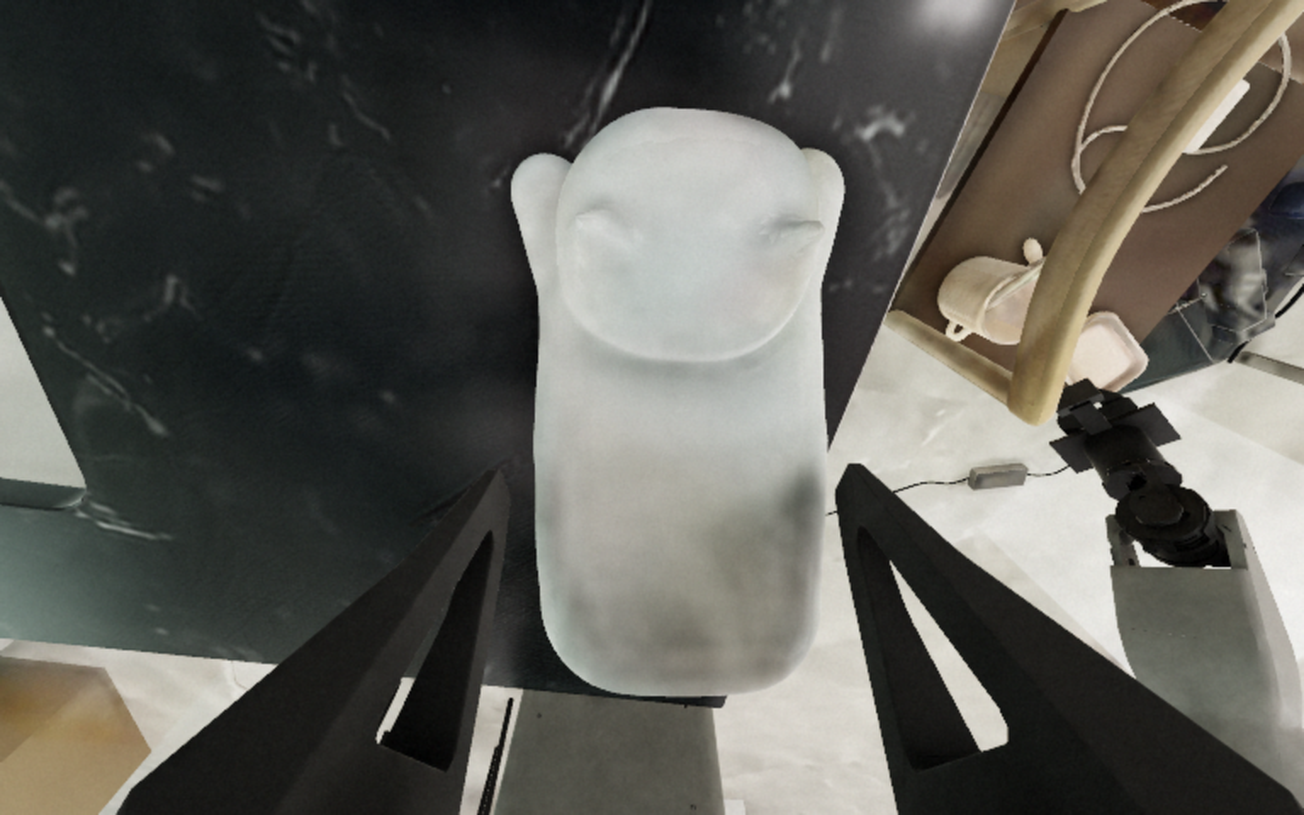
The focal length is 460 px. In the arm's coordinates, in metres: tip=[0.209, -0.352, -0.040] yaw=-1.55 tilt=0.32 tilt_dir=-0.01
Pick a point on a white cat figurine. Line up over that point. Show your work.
White cat figurine: pixel (730, 413)
Spot straight below the gripper: (666, 409)
Error right in the picture: about 0.015 m
Error up in the picture: about 0.016 m
Picture right, in the arm's axes = (cos(yaw), sin(yaw)) = (cos(-1.55), sin(-1.55)) = (0.021, -1.000)
Picture up, in the arm's axes = (-sin(yaw), cos(yaw)) = (1.000, 0.021)
Move = error right * picture right + error up * picture up = 0.015 * (0.021, -1.000) + 0.016 * (1.000, 0.021) = (0.016, -0.015) m
New position = tip + move = (0.209, -0.352) + (0.016, -0.015) = (0.225, -0.367) m
Length of the move = sqrt(0.016^2 + (-0.015)^2) = 0.022 m
Already lined up (within 0.02 m)? 0.022 >= 0.02, so no
